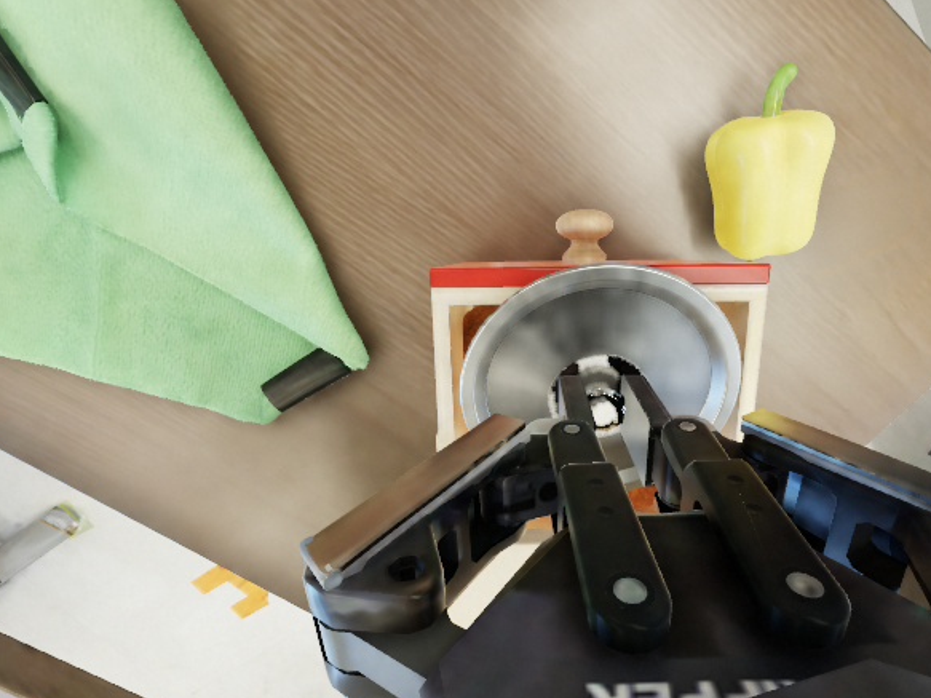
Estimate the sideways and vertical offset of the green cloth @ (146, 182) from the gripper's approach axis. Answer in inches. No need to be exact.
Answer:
left: 8 inches, up: 3 inches
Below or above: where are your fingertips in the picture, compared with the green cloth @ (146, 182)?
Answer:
below
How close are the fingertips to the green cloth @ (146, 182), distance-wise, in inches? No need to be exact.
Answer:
9 inches
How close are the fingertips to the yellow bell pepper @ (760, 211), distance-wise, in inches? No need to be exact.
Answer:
4 inches
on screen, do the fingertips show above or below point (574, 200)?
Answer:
below
